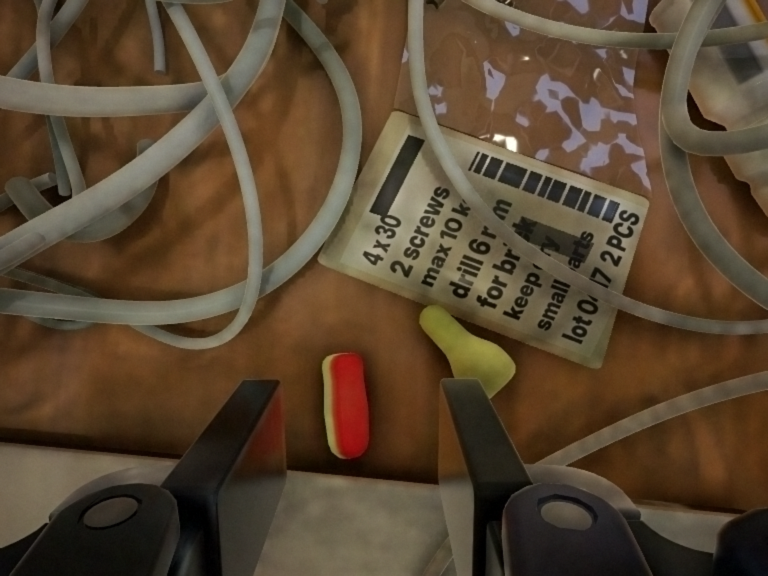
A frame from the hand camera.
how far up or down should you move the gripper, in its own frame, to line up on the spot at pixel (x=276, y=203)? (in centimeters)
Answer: The up/down offset of the spot at pixel (x=276, y=203) from the tool axis, in the gripper's own frame, is 4.2 centimeters up.
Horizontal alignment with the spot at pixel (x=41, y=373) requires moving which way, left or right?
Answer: Relative to the gripper, the spot at pixel (x=41, y=373) is on the left.
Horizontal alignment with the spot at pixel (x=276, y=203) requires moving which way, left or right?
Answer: Relative to the gripper, the spot at pixel (x=276, y=203) is on the left.
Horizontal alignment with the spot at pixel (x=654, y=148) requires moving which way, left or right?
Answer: Relative to the gripper, the spot at pixel (x=654, y=148) is on the right.
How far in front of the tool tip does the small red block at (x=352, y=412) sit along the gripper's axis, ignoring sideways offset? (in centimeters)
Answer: Moving straight along its axis, the tool tip reaches the level of the small red block at (x=352, y=412) after 2.9 centimeters.
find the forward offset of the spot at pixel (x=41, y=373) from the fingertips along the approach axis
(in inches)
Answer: Ignoring sideways offset, the spot at pixel (x=41, y=373) is ahead of the fingertips along the gripper's pointing direction by 1.8 inches.
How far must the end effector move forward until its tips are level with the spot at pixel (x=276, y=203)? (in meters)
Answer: The gripper's remaining advance to be level with the spot at pixel (x=276, y=203) is 0.054 meters.
